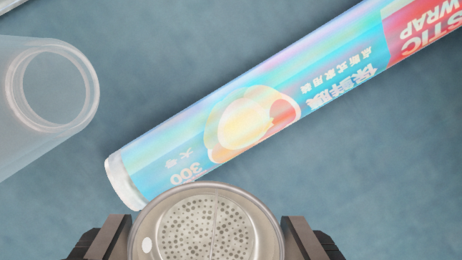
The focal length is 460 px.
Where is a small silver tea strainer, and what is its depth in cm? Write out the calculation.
Location: (199, 225)
Opposite edges: (127, 254), (284, 254)
Span in pixels = 284 − 127 = 157 px
Real span ≈ 5.0 cm
Distance from the camera = focal length × real span / span in pixels = 460 × 5.0 / 157 = 14.6 cm
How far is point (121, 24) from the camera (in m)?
0.320
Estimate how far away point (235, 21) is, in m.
0.318
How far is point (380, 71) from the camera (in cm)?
29.4
